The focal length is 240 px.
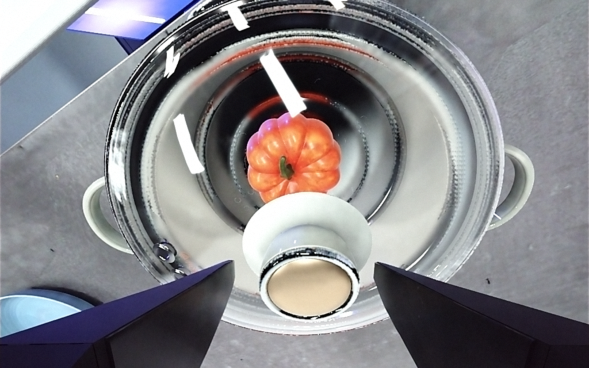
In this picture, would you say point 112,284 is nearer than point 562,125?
No

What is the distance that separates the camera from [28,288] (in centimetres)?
38.0

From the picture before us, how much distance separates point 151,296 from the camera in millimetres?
68

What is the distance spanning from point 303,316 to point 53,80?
133.4 cm

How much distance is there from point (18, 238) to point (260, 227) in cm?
42.7

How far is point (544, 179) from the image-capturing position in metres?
0.29

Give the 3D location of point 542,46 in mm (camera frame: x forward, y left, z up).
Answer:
(231, -237, 131)

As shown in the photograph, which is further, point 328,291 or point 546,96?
point 546,96

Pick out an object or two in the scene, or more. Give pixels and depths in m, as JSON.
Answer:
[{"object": "green steamer", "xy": [509, 203], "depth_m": 0.172}]

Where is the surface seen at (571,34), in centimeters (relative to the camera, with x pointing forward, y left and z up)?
(22.6, -25.9, 14.0)

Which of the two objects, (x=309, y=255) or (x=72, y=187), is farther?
(x=72, y=187)

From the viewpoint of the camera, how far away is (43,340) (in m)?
0.04

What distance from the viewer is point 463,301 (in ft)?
0.22

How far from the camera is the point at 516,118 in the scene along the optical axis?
0.856 ft

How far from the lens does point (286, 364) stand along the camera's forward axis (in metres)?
0.48

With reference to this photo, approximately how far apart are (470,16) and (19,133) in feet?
5.12

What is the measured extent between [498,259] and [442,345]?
1.260 ft

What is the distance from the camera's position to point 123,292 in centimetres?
38.5
